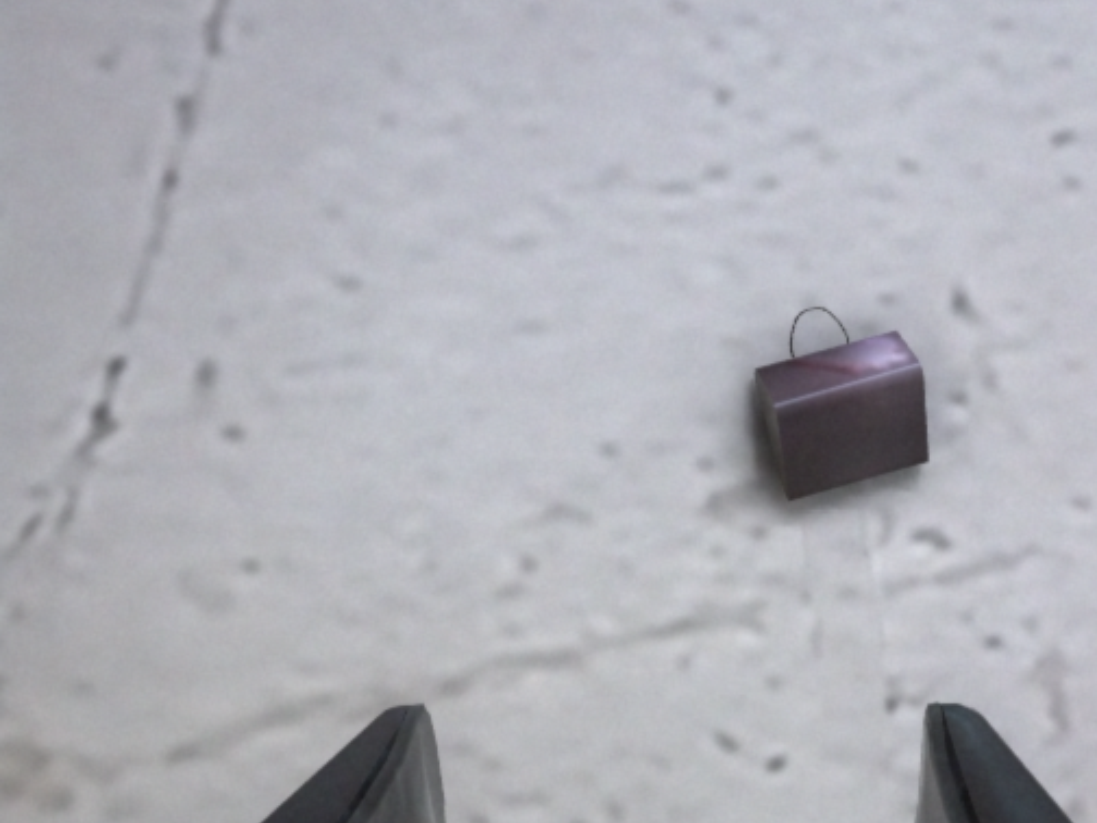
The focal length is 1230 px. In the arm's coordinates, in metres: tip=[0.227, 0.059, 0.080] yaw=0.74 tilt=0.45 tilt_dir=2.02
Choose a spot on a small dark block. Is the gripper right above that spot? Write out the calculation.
Small dark block: at (856, 425)
Going straight down, the gripper lands at: (628, 588)
Error right in the picture ≈ 0.028 m
Error up in the picture ≈ 0.022 m
Picture right, in the arm's axes = (cos(yaw), sin(yaw)) = (cos(0.74), sin(0.74)) = (0.738, 0.674)
Picture up, in the arm's axes = (-sin(yaw), cos(yaw)) = (-0.674, 0.738)
Move = error right * picture right + error up * picture up = 0.028 * (0.738, 0.674) + 0.022 * (-0.674, 0.738) = (0.006, 0.035) m
Target = tip + move = (0.227, 0.059) + (0.006, 0.035) = (0.233, 0.094) m
Distance to move = sqrt(0.006^2 + 0.035^2) = 0.036 m
Lined up (within 0.02 m)? 0.036 >= 0.02, so no
